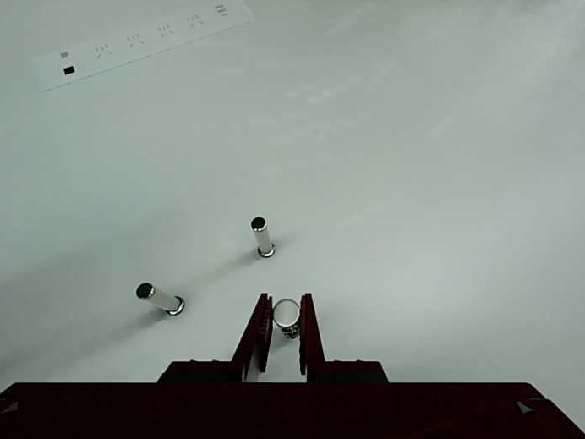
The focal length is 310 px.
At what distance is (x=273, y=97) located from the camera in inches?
14.92

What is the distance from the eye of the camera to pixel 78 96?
38.9cm

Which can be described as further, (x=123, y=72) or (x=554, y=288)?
(x=123, y=72)

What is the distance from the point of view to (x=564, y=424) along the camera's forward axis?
7.9 centimetres

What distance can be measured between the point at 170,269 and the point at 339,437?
0.247 meters

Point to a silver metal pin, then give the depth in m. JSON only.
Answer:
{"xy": [287, 315], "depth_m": 0.181}

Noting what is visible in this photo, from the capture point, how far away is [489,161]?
1.085 feet

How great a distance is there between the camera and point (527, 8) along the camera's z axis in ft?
1.447

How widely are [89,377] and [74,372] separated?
1.3cm

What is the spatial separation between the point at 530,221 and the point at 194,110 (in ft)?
1.245

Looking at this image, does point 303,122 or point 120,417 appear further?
point 303,122

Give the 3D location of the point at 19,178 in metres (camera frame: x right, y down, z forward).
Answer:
(-0.286, -0.044, 0.339)

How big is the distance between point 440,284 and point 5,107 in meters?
0.522

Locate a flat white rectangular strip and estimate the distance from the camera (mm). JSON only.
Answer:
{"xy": [87, 61], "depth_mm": 410}

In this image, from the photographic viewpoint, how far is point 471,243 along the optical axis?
11.48 inches

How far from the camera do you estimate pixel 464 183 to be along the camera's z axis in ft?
1.048

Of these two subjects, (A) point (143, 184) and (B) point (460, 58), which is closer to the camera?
(A) point (143, 184)

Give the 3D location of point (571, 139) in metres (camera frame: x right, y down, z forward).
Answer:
(0.313, -0.090, 0.340)

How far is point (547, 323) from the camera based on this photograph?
25.9 cm
